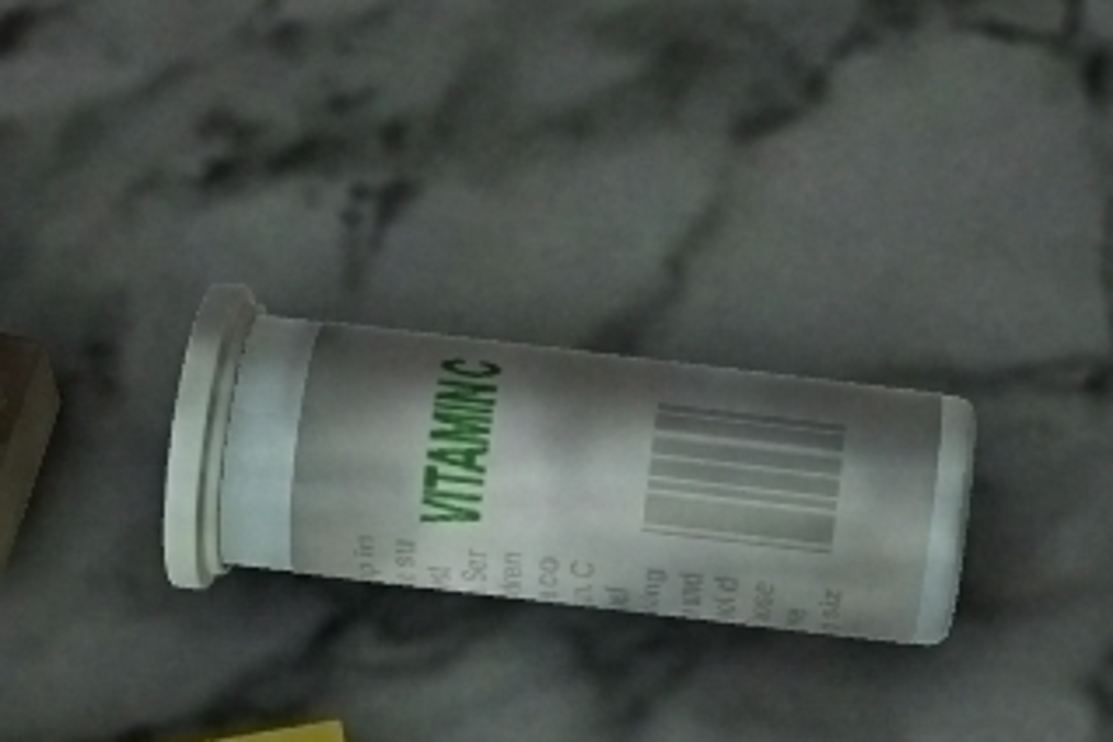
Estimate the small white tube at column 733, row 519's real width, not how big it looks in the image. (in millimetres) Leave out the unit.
28
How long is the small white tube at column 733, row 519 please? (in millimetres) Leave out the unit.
80
